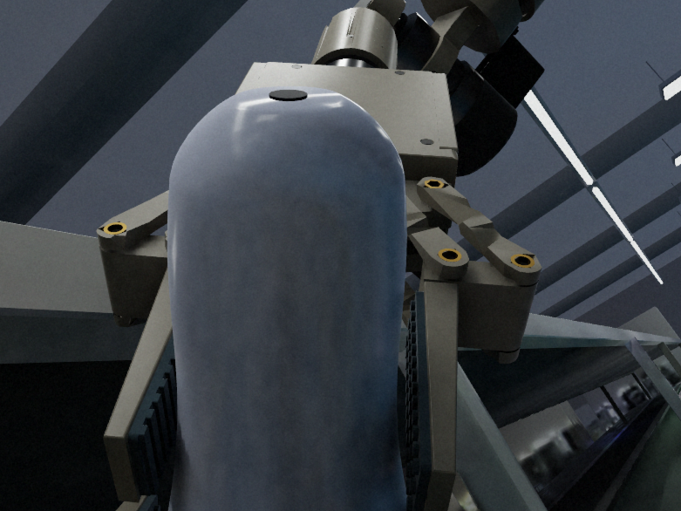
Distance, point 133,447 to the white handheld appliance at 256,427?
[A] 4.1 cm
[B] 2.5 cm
[B] 2.5 cm
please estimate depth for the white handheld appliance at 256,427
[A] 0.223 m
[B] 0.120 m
[B] 0.120 m
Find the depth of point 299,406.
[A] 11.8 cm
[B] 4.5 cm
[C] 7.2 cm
[A] 11.8 cm
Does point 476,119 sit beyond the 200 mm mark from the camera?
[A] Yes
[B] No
[A] Yes
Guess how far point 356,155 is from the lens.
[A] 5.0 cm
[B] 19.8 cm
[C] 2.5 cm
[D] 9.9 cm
[D] 9.9 cm
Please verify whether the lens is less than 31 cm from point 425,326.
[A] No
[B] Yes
[B] Yes
